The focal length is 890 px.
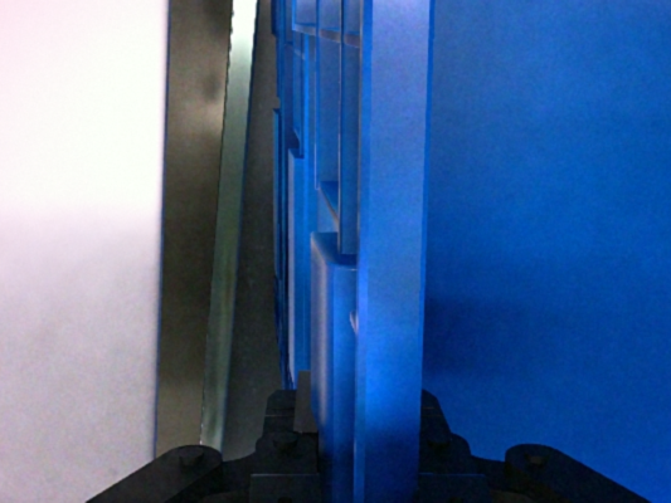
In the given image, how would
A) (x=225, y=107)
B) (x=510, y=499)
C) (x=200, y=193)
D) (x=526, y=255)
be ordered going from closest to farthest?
1. (x=510, y=499)
2. (x=526, y=255)
3. (x=225, y=107)
4. (x=200, y=193)

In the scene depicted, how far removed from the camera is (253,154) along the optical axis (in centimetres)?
67.5

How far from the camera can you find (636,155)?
1.036ft

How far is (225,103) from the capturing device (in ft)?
2.02

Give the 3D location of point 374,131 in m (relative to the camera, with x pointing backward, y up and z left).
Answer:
(-0.134, 0.018, -0.006)

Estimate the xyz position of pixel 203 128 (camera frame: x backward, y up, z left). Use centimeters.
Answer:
(-114.2, 15.8, 17.0)

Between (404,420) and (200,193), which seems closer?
(404,420)

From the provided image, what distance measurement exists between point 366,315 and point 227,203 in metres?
0.50

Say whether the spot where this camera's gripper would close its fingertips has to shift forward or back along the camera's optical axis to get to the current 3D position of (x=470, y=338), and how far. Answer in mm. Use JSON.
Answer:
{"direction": "forward", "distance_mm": 109}

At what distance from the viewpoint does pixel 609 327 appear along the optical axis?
332mm

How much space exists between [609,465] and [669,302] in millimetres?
68

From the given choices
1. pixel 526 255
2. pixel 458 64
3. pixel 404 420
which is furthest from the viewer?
pixel 526 255

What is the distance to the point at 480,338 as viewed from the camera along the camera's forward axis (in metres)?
0.33

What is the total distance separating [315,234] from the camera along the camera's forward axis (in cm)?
18.6

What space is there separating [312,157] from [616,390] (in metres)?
0.14

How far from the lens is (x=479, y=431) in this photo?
0.34 m

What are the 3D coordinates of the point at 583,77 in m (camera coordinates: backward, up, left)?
(-0.306, 0.059, -0.084)

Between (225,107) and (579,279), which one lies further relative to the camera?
(225,107)

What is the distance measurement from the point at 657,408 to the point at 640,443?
0.61 inches

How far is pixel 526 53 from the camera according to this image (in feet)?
0.99

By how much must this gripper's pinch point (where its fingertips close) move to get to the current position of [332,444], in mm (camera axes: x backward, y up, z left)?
(44, 3, 5)

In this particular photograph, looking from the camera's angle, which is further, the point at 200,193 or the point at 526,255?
the point at 200,193

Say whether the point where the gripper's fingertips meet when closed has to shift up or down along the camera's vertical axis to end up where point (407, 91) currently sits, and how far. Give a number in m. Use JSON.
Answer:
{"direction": "up", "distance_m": 0.065}

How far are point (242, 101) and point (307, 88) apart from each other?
29.3 centimetres

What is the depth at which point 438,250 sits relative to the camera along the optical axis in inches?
12.46

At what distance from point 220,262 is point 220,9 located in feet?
1.83

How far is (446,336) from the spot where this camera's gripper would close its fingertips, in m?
0.11
